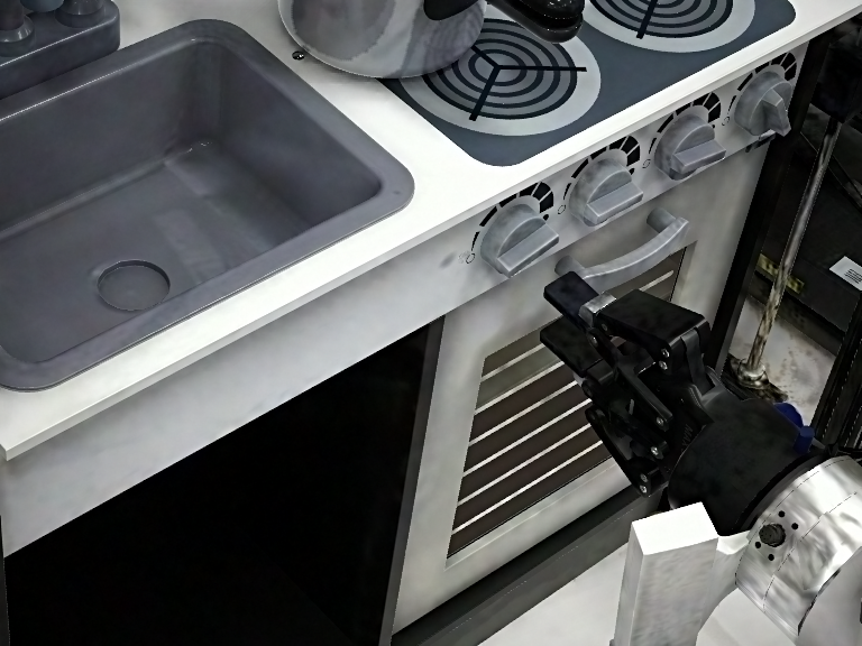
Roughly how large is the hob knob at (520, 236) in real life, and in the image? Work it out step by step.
Actual span ≈ 4.0 cm
Opposite edges: (489, 265), (542, 217)
Apparent span = √((542 − 489)² + (265 − 217)²) = 72 px
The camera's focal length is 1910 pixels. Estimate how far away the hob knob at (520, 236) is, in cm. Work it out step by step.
Depth = focal length × actual span / apparent span = 1910 × 4.0 / 72 = 106.1 cm
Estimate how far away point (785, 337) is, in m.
1.704
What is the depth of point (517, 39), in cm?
110.2
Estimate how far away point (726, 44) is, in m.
1.122
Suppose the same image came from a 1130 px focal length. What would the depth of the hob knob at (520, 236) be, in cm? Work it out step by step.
Depth = focal length × actual span / apparent span = 1130 × 4.0 / 72 = 62.8 cm
